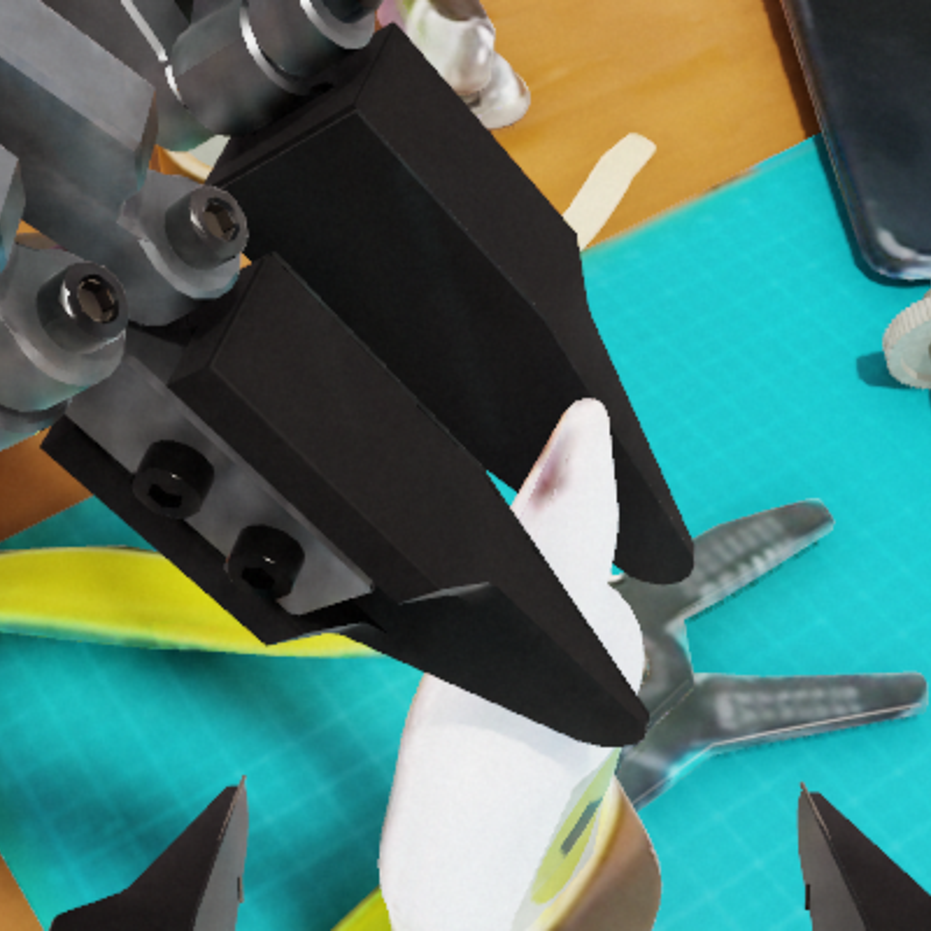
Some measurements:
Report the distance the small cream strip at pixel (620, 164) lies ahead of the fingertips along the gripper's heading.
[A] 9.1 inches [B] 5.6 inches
[A] 9.1 inches

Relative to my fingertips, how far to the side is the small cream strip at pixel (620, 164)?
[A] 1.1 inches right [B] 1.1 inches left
[A] 1.1 inches right

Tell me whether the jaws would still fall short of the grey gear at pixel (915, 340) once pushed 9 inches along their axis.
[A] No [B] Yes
[A] No

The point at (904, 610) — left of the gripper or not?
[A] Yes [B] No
[B] No

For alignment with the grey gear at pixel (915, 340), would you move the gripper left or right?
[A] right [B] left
[A] right

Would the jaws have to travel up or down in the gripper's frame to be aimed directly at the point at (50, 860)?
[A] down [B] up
[A] down

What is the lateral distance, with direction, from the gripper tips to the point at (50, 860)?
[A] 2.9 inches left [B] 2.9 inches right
[A] 2.9 inches left

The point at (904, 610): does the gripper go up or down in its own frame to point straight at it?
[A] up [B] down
[B] down

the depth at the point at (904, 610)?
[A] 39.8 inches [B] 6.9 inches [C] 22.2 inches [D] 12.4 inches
[D] 12.4 inches

